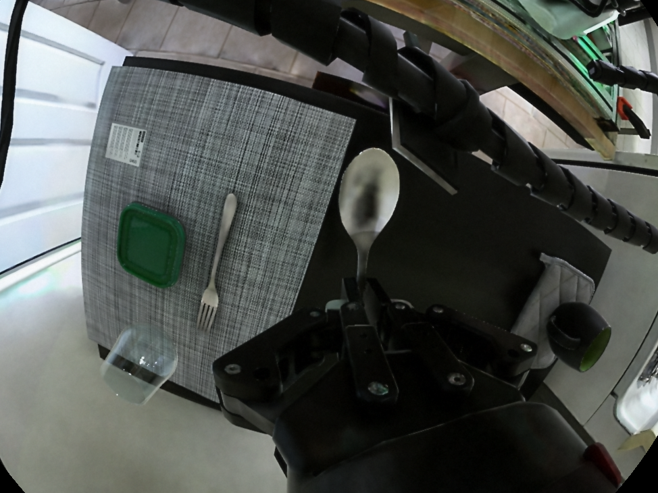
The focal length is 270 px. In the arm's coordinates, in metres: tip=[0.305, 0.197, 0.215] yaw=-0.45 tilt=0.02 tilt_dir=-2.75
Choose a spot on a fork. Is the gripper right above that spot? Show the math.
Fork: pixel (213, 300)
Where the gripper would land: (338, 236)
Error right in the picture: about -0.151 m
Error up in the picture: about -0.089 m
Picture right, in the arm's axes = (cos(yaw), sin(yaw)) = (cos(-0.45), sin(-0.45)) = (0.900, -0.435)
Picture up, in the arm's axes = (-sin(yaw), cos(yaw)) = (0.435, 0.900)
Move = error right * picture right + error up * picture up = -0.151 * (0.900, -0.435) + (-0.089) * (0.435, 0.900) = (-0.175, -0.014) m
New position = tip + move = (0.305, 0.197) + (-0.175, -0.014) = (0.130, 0.183) m
Length of the move = sqrt((-0.175)^2 + (-0.014)^2) = 0.176 m
Lined up (within 0.02 m)? 0.176 >= 0.02, so no
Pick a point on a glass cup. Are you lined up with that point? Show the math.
Glass cup: pixel (149, 364)
Where the gripper would land: (338, 236)
Error right in the picture: about -0.219 m
Error up in the picture: about -0.146 m
Picture right, in the arm's axes = (cos(yaw), sin(yaw)) = (cos(-0.45), sin(-0.45)) = (0.900, -0.435)
Picture up, in the arm's axes = (-sin(yaw), cos(yaw)) = (0.435, 0.900)
Move = error right * picture right + error up * picture up = -0.219 * (0.900, -0.435) + (-0.146) * (0.435, 0.900) = (-0.261, -0.036) m
New position = tip + move = (0.305, 0.197) + (-0.261, -0.036) = (0.044, 0.161) m
Length of the move = sqrt((-0.261)^2 + (-0.036)^2) = 0.263 m
Lined up (within 0.02 m)? 0.263 >= 0.02, so no
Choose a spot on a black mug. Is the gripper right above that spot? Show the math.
Black mug: pixel (572, 326)
Where the gripper would land: (338, 236)
Error right in the picture: about 0.371 m
Error up in the picture: about -0.114 m
Picture right, in the arm's axes = (cos(yaw), sin(yaw)) = (cos(-0.45), sin(-0.45)) = (0.900, -0.435)
Picture up, in the arm's axes = (-sin(yaw), cos(yaw)) = (0.435, 0.900)
Move = error right * picture right + error up * picture up = 0.371 * (0.900, -0.435) + (-0.114) * (0.435, 0.900) = (0.284, -0.264) m
New position = tip + move = (0.305, 0.197) + (0.284, -0.264) = (0.589, -0.067) m
Length of the move = sqrt(0.284^2 + (-0.264)^2) = 0.388 m
Lined up (within 0.02 m)? 0.388 >= 0.02, so no
